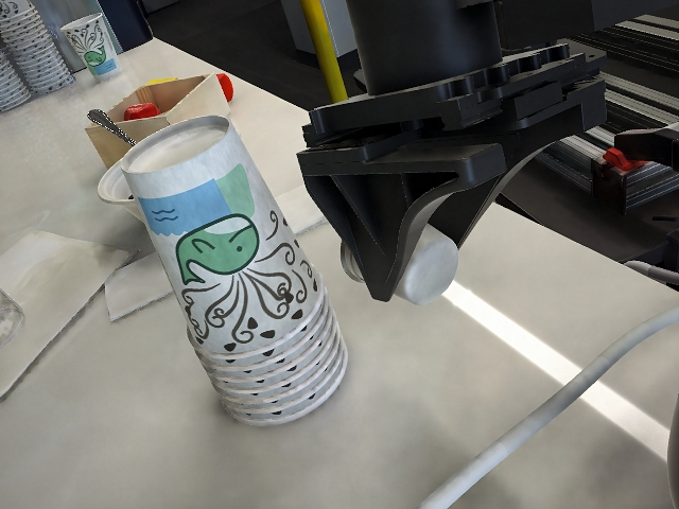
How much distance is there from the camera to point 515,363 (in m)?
0.340

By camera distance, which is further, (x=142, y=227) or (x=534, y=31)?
(x=142, y=227)

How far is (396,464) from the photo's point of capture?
30.9 cm

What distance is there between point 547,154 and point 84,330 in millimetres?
449

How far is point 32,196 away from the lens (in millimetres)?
786

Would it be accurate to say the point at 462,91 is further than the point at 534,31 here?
Yes

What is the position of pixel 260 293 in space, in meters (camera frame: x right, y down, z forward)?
(-0.042, 0.021, 0.307)

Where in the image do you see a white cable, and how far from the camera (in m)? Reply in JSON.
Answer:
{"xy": [480, 462], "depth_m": 0.224}

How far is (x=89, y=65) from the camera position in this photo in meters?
1.193

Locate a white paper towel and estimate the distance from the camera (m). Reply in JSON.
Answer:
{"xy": [55, 283], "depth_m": 0.564}

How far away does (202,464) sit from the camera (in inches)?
13.61

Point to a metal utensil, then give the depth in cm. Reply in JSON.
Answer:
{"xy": [101, 119], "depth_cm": 67.2}

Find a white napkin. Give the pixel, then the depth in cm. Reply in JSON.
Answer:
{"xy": [141, 284], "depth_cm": 52.0}

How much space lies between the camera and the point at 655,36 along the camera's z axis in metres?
0.641

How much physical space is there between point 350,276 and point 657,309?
0.605 ft

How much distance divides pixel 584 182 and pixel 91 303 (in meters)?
0.453

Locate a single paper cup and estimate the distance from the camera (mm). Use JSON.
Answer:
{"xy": [79, 34], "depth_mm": 1147}

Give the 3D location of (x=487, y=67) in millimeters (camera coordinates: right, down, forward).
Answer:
(56, -71, 221)

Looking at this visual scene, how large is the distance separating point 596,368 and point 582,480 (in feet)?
0.191

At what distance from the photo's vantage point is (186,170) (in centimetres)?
26.9

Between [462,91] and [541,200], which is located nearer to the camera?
[462,91]

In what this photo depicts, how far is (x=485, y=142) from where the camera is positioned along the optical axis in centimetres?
26.6
